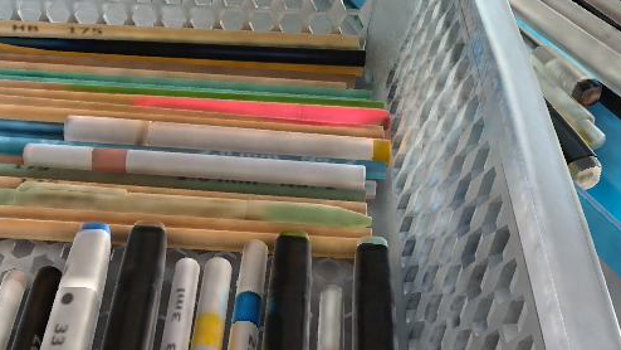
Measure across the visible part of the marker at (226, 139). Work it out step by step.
Physical size ≈ 13.0 cm
Opposite edges: (64, 126), (390, 154)
Size in pixels = √((390 - 64)² + (154 - 126)²) = 327 px
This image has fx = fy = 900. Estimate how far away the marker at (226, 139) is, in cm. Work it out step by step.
Distance from the camera = focal length × physical size / size in pixels = 900 × 13.0 / 327 = 35.8 cm
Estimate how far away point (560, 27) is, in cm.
39.6
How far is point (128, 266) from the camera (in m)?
0.298
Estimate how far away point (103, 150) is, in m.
0.350
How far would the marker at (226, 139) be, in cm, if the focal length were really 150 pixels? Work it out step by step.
Distance from the camera = focal length × physical size / size in pixels = 150 × 13.0 / 327 = 6.0 cm
